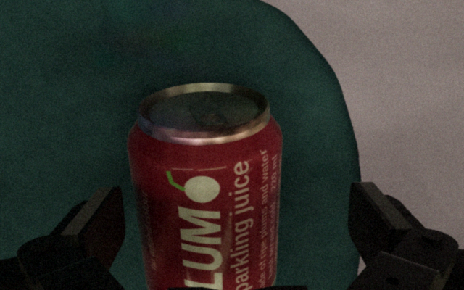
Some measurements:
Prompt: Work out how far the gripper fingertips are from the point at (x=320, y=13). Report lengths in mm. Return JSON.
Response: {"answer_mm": 84}

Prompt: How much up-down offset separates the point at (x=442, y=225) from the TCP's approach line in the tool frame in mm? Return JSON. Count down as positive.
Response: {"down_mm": 36}

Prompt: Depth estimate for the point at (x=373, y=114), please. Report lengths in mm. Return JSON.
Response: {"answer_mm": 180}

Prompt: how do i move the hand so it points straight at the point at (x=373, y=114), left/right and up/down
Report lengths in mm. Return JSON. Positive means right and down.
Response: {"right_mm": 64, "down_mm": -26}

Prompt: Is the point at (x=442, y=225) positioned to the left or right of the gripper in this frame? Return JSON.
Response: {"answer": "right"}

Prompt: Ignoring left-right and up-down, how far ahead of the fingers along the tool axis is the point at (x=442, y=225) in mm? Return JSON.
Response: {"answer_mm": 47}

